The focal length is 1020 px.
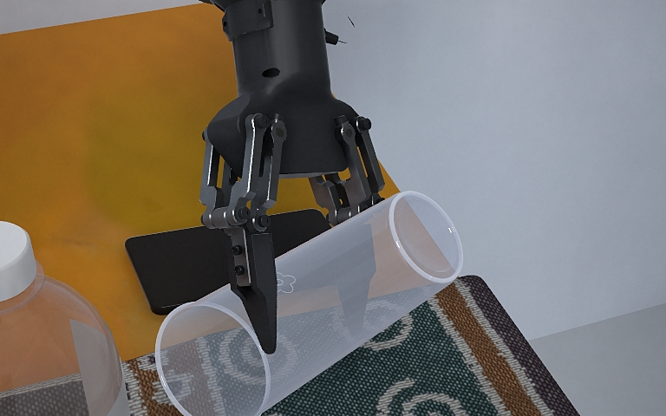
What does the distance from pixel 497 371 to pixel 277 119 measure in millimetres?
241

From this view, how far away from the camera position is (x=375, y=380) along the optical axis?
2.086ft

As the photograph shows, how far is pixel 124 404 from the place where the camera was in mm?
449

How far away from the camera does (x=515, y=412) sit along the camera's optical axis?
61.8 cm

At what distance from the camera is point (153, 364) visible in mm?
632

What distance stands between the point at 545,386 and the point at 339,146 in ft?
0.699

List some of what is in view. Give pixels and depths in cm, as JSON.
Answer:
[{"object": "frosted plastic cup", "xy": [323, 327], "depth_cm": 49.5}]

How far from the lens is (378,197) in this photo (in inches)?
22.26

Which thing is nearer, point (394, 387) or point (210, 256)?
point (394, 387)

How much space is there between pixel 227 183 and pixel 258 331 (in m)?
0.077

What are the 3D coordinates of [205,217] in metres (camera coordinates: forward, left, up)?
(0.499, 0.063, -0.005)

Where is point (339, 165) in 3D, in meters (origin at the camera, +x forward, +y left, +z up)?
(0.543, -0.003, 0.023)

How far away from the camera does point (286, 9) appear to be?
0.514m

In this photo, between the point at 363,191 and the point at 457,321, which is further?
the point at 457,321

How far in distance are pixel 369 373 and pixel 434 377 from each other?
4.0 cm

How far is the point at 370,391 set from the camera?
62.8 cm

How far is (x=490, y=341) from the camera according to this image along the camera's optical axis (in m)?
0.664
